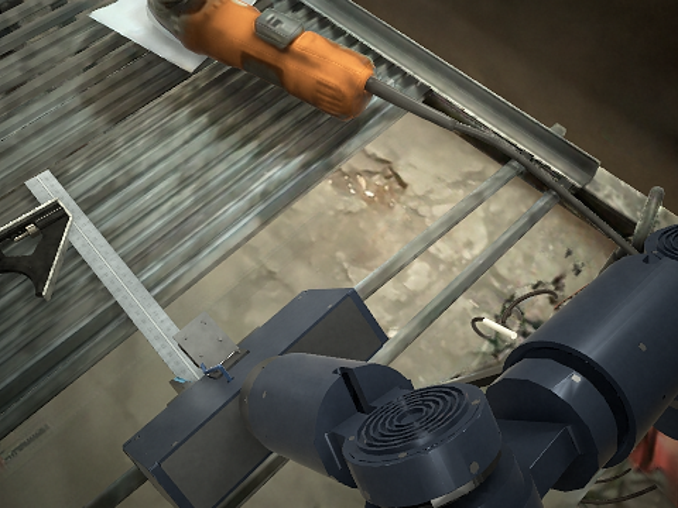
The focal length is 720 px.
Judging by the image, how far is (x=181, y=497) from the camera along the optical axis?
0.392 meters

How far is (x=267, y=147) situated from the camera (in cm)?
71.9

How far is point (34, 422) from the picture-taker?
1.464 m

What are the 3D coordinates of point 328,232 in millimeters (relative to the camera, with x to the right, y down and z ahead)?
(-26, -53, 1741)

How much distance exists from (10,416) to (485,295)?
4.056ft

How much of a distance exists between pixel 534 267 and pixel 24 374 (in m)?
1.322

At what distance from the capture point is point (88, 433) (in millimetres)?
1452

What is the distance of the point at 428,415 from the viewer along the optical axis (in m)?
0.285

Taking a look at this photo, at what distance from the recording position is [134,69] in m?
0.780

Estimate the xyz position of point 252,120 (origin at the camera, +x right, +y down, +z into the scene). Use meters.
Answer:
(-0.089, -0.137, 0.740)

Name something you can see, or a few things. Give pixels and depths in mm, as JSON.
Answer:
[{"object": "orange angle grinder", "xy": [209, 30], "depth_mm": 740}, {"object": "combination square", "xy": [62, 219], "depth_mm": 654}]

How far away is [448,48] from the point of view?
83.50 inches

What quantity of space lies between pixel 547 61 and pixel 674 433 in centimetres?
178.7

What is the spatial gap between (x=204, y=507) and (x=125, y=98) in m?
0.500

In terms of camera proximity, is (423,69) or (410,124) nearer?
(423,69)

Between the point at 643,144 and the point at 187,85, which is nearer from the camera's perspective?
the point at 187,85

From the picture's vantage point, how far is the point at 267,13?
2.374 ft

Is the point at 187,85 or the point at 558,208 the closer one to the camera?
the point at 187,85
